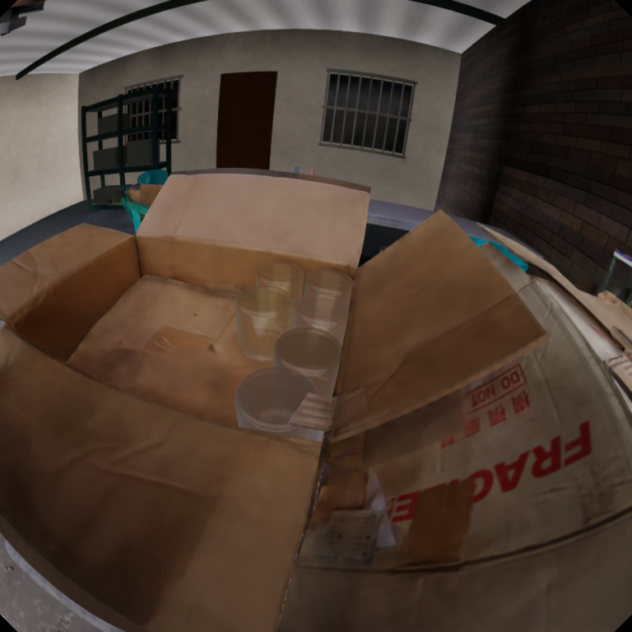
What is the distance between the camera and the spot at (549, 540)? In inches, please. Answer: Depth: 4.0 inches.
What is the distance between the camera and the spot at (624, 420)? In inches, please. Answer: Depth: 4.3 inches.
What is the distance between the camera and the spot at (400, 422)? In inches, please. Answer: Depth: 11.7 inches.
What is the distance between the camera and the spot at (211, 375)? In inches, please. Answer: Depth: 11.8 inches.
What is the distance between the camera and the spot at (271, 609)? In inches, please. Answer: Depth: 3.3 inches.
